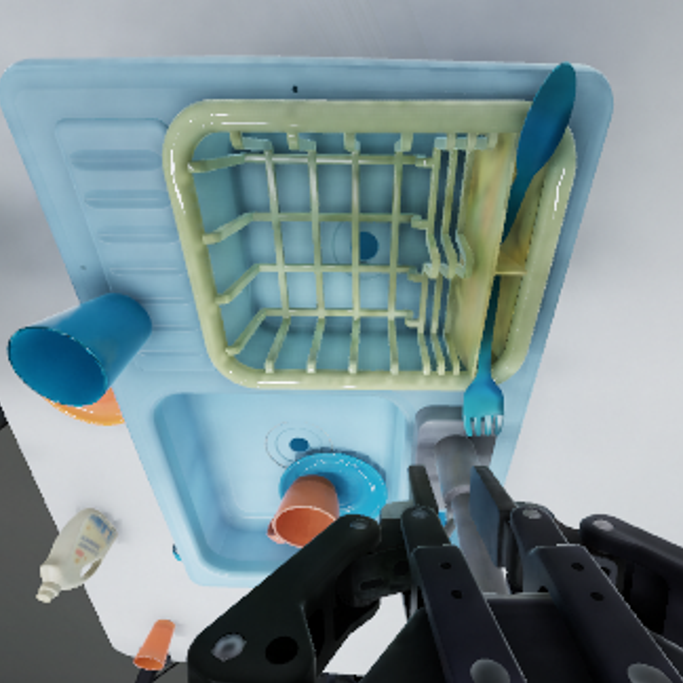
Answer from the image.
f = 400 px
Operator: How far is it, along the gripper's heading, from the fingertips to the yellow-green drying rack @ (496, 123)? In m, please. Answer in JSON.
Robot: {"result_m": 0.028}
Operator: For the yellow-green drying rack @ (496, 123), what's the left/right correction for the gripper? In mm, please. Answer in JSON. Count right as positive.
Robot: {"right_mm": 20}
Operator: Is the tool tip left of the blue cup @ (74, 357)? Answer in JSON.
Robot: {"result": false}
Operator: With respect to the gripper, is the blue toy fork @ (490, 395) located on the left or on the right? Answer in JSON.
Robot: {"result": "right"}
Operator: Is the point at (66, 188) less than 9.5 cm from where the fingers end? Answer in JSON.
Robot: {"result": false}
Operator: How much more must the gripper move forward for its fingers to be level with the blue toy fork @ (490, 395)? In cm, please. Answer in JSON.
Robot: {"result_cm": 6.9}
